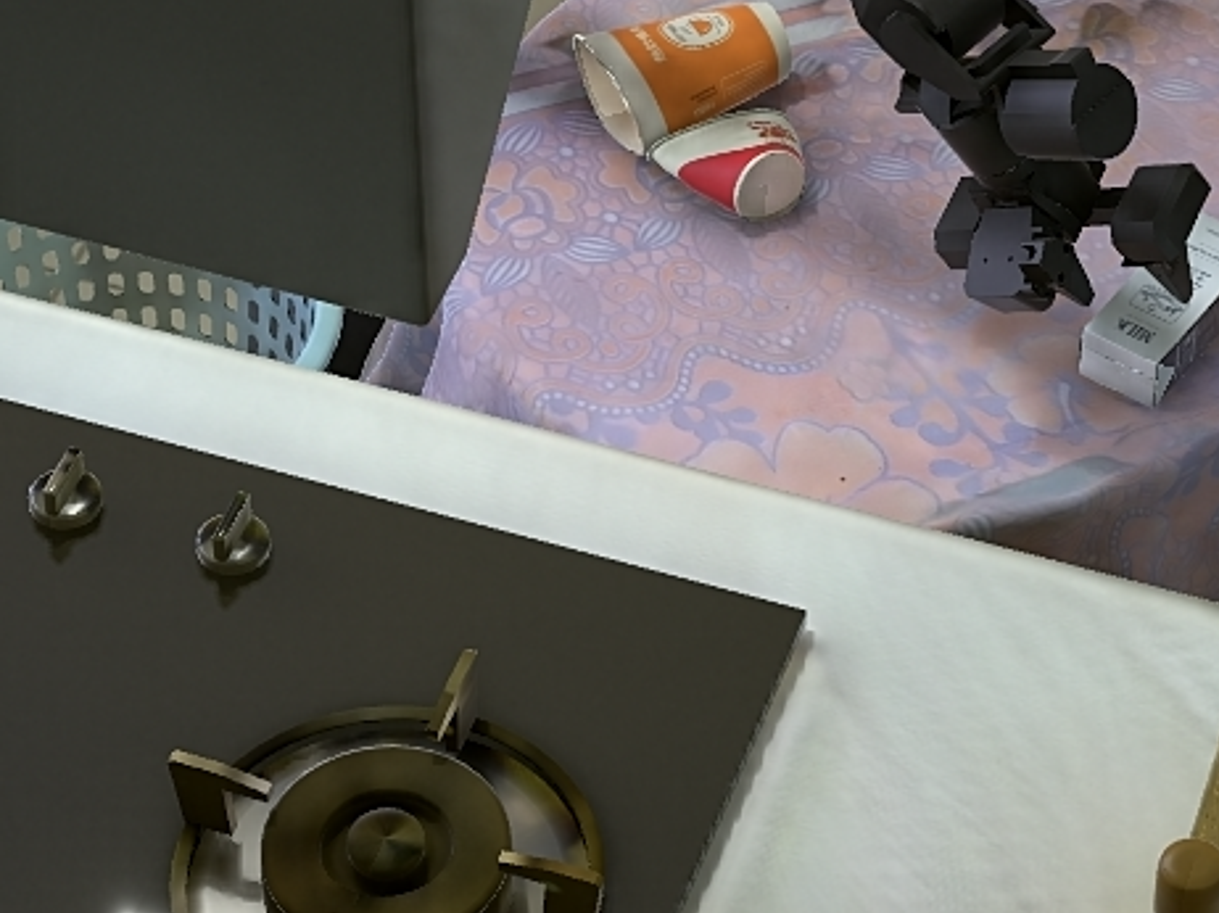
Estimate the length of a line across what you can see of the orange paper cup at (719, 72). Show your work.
True span ≈ 13.5 cm
Endpoints: (591, 98), (791, 58)
Apparent span = √((791 − 591)² + (98 − 58)²) = 204 px
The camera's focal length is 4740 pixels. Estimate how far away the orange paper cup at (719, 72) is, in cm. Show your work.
Distance = focal length × true span ÷ apparent span = 4740 × 13.5 ÷ 204 = 313.7 cm
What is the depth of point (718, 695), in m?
2.61
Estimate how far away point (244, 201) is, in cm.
172.1
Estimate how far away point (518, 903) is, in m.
2.50
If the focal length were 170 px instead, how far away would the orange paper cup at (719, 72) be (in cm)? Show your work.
Distance = focal length × true span ÷ apparent span = 170 × 13.5 ÷ 204 = 11.2 cm
